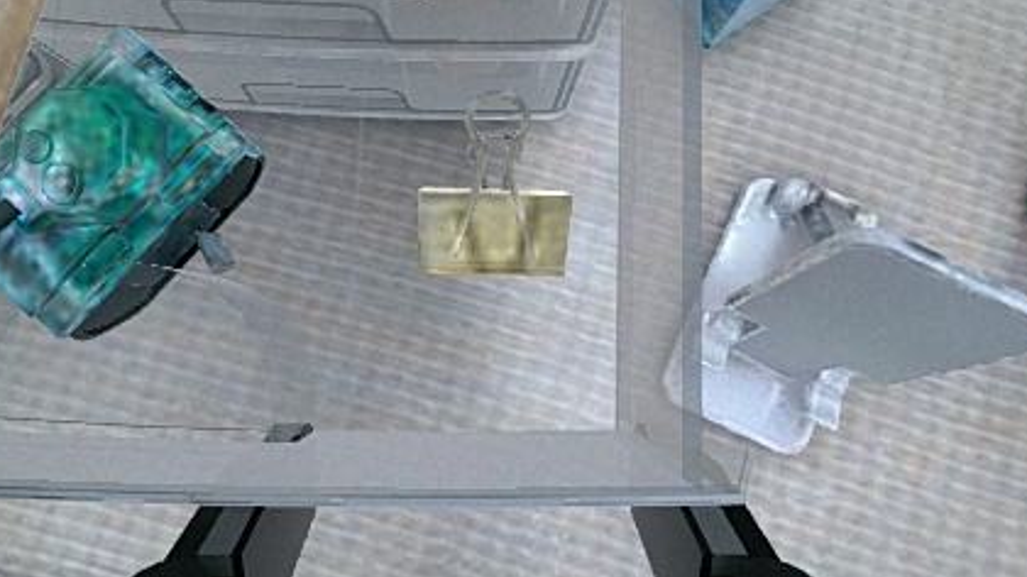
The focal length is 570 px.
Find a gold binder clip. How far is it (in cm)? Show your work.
Position in the image: (490, 226)
Opposite edges: (493, 91), (493, 273)
Size in the image = 273 − 91 = 182 px
Physical size ≈ 3.8 cm
Distance = focal length × physical size ÷ size in the image = 570 × 3.8 ÷ 182 = 11.9 cm
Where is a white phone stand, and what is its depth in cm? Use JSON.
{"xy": [786, 272], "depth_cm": 18.1}
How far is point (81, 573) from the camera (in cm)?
24.4
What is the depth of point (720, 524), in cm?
9.0
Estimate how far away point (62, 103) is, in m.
0.10
